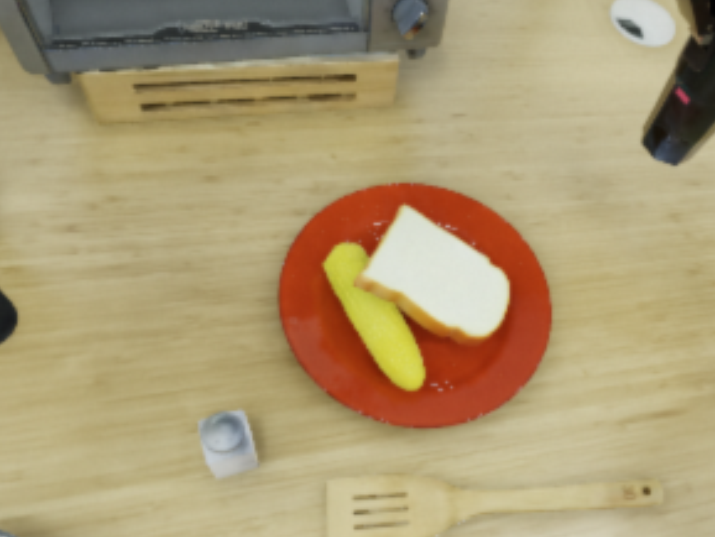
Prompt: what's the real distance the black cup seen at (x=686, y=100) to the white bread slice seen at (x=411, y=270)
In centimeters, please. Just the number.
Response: 27.4

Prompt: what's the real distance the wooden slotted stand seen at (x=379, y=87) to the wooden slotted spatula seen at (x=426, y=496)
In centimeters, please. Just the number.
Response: 43.3

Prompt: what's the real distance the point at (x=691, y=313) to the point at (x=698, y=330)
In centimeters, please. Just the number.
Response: 2.1

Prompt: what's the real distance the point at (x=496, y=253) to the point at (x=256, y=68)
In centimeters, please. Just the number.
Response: 29.5

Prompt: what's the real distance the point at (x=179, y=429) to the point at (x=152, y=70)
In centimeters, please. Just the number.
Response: 33.5

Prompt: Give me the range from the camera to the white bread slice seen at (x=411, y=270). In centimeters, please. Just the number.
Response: 57.3

